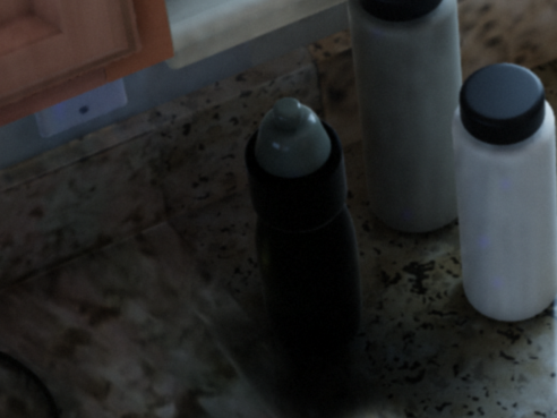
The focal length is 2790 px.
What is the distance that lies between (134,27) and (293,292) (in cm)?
46.7

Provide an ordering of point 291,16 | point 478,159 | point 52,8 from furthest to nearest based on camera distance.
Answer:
point 291,16 > point 478,159 > point 52,8

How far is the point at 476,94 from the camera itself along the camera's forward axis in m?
1.882

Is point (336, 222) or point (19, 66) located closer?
point (19, 66)

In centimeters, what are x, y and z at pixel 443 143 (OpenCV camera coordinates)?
(11.9, -4.7, 201.3)

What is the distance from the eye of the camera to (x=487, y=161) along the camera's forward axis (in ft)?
6.190

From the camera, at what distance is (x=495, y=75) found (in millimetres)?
1892

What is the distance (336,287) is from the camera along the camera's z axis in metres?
1.959

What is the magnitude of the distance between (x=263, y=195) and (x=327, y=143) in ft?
0.185

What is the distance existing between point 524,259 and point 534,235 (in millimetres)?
24

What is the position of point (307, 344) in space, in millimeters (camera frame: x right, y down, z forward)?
(21, 97, 2002)

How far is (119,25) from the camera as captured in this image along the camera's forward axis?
1515 mm

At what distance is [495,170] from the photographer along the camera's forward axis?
1.892 meters

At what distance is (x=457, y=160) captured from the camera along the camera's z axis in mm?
1916

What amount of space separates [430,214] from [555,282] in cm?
11.1

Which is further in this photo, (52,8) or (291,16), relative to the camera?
(291,16)

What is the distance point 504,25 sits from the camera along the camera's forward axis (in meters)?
2.128
